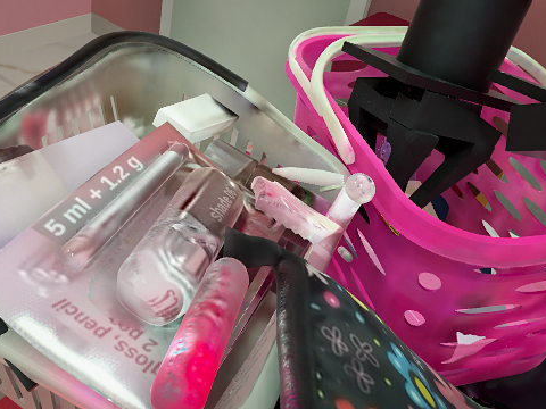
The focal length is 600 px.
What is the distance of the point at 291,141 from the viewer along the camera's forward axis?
32.7cm

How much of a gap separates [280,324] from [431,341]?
0.126 m

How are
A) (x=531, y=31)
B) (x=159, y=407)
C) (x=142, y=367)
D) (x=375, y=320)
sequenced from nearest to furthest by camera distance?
(x=159, y=407) → (x=142, y=367) → (x=375, y=320) → (x=531, y=31)

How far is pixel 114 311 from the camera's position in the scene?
0.676 feet

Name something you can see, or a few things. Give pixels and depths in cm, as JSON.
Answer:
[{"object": "basket", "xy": [65, 68], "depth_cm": 26.4}]

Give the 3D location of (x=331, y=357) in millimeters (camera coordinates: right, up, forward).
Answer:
(21, -56, 222)

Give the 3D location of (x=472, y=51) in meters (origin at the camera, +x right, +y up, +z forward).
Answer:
(0.107, 0.082, 0.327)

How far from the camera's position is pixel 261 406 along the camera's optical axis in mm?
207

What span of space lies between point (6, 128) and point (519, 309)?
26.0cm

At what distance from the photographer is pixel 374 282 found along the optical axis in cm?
32.8

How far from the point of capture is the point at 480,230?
460 mm

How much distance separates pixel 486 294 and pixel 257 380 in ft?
0.448

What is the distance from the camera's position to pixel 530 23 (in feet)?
6.157

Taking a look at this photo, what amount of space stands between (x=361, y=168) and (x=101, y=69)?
0.142 m

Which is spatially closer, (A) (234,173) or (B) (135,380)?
(B) (135,380)

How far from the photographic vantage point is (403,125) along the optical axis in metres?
0.333

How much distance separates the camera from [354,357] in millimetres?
230

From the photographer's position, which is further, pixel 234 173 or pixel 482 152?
pixel 482 152
